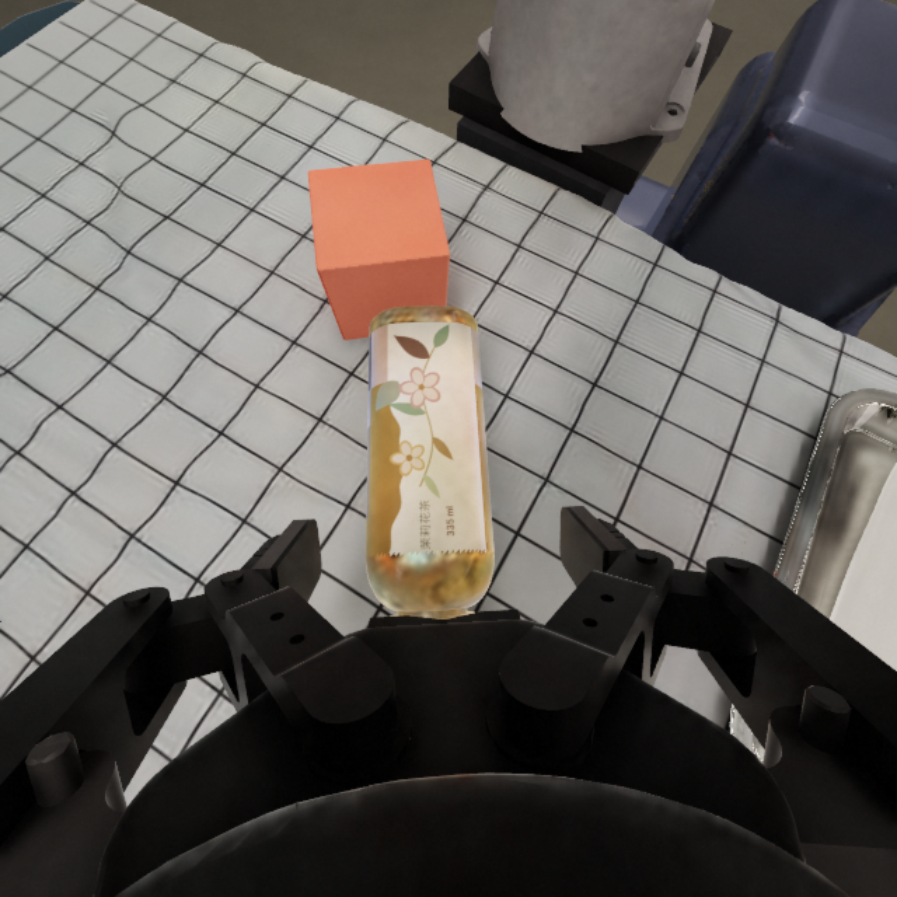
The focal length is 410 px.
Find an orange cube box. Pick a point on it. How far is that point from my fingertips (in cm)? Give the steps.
Where the fingertips would meet: pixel (440, 532), depth ≈ 15.3 cm
Orange cube box: pixel (388, 265), depth ≈ 22.2 cm
Ahead = object depth − fingertip depth = 22.2 − 15.3 = 6.9 cm
Right of the fingertips ≈ -2.9 cm
Down from the fingertips ≈ -12.9 cm
Total distance = √(ahead² + right² + down²) = √(6.9² + (-2.9)² + (-12.9)²) = 14.9 cm
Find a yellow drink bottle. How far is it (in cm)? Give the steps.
Position in the image: (409, 481)
Edge pixels: (367, 462), (487, 462)
Size in pixels = 487 − 367 = 120 px
Actual size ≈ 5.8 cm
Distance = focal length × actual size / size in pixels = 410 × 5.8 / 120 = 19.8 cm
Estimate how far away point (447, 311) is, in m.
0.218
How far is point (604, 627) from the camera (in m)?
0.070
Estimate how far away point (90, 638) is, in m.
0.080
